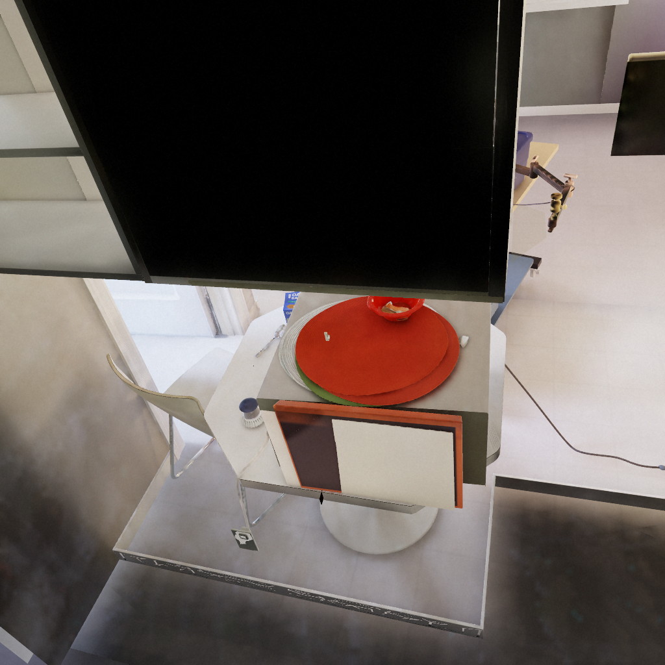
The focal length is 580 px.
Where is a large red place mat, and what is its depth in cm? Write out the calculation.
Position in the image: (358, 339)
Opposite edges: (295, 345), (447, 345)
Span in the image = 447 - 295 = 152 px
Physical span: about 39.1 cm
Depth = focal length * physical span / span in the image = 580 * 39.1 / 152 = 149.2 cm
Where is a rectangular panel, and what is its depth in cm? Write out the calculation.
Position in the image: (384, 476)
Opposite edges: (337, 457), (453, 471)
Span in the image = sqrt((453 - 337)^2 + (471 - 457)^2) = 117 px
Physical span: about 28.0 cm
Depth = focal length * physical span / span in the image = 580 * 28.0 / 117 = 138.8 cm
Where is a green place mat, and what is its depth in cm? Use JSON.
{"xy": [328, 397], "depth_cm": 136.6}
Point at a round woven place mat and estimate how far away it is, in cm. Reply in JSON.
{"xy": [291, 338], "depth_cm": 155.6}
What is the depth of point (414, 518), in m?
2.214
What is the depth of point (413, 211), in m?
0.905
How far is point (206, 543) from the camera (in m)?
2.288
